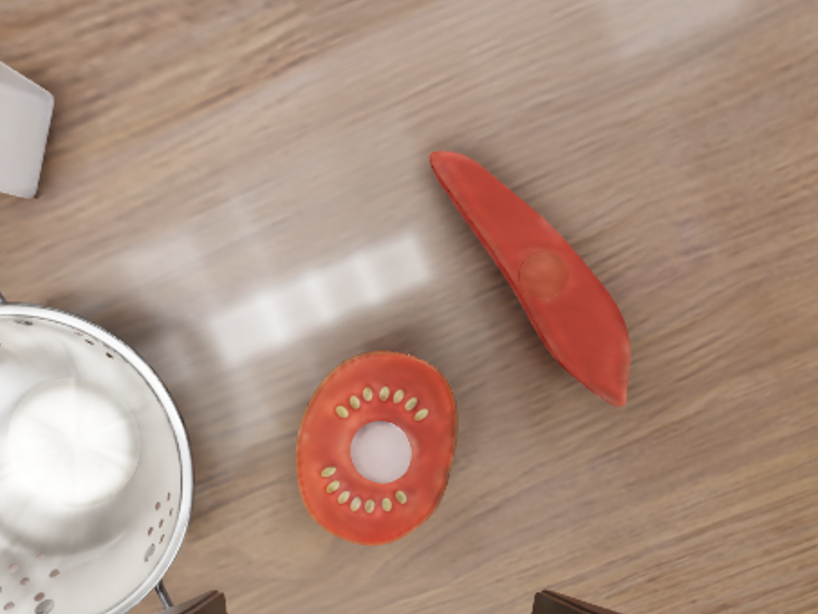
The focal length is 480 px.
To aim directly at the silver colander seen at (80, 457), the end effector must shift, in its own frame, down.
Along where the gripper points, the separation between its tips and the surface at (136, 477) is 6.5 cm.
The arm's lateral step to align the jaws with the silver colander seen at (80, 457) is 10.0 cm to the left.
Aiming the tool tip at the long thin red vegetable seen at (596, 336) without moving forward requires 7.2 cm to the right and 3.1 cm up.
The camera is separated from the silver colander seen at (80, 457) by 16.8 cm.
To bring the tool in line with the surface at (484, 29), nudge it right.
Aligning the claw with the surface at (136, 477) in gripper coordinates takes 8.0 cm to the left and 2.0 cm down.
